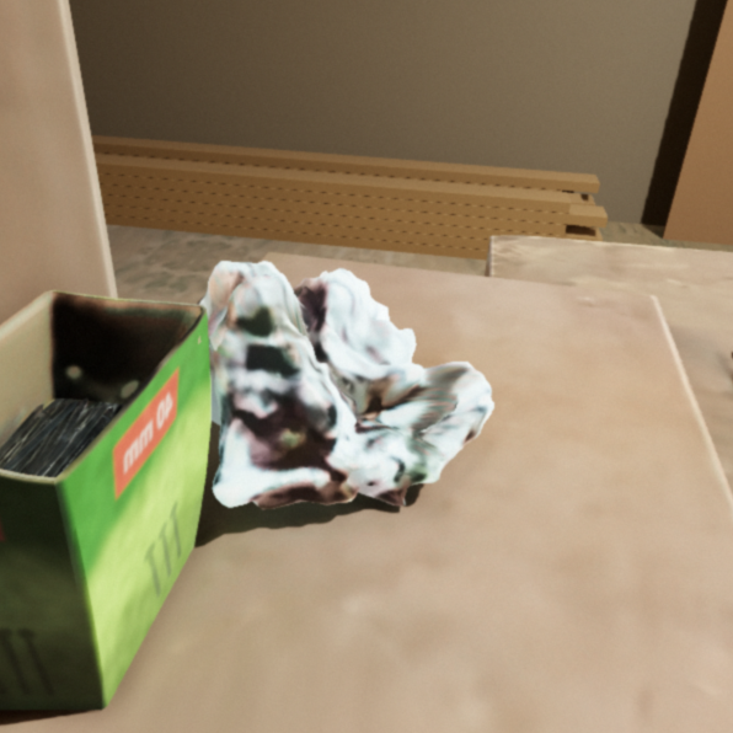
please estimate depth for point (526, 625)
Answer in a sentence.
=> The depth is 7.7 in.
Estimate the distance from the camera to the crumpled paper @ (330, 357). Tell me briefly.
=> 9.3 in, roughly.
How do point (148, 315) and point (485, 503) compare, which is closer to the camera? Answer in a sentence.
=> It's point (148, 315).
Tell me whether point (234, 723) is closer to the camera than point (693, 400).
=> yes
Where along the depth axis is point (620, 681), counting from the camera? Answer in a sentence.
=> I'd estimate 7.2 in.
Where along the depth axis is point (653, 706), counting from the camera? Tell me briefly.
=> 6.9 in.
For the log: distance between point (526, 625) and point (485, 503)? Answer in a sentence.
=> It comes to 2.0 in.
